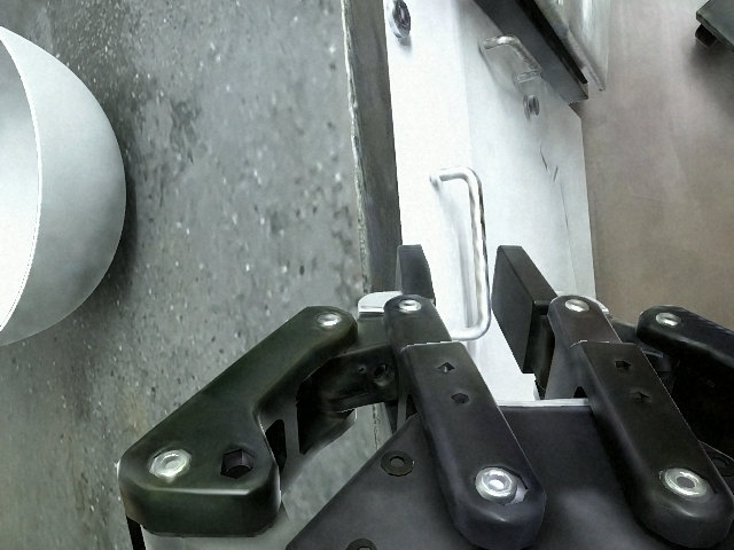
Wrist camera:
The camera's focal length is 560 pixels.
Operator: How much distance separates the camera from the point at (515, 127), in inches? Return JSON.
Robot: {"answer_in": 22.0}
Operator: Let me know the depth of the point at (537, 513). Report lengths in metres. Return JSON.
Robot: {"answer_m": 0.071}
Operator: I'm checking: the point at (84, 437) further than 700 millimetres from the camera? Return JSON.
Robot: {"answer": false}
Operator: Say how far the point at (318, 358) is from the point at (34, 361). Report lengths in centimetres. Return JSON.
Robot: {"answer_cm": 33.0}
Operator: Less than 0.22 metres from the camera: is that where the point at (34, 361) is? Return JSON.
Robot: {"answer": false}
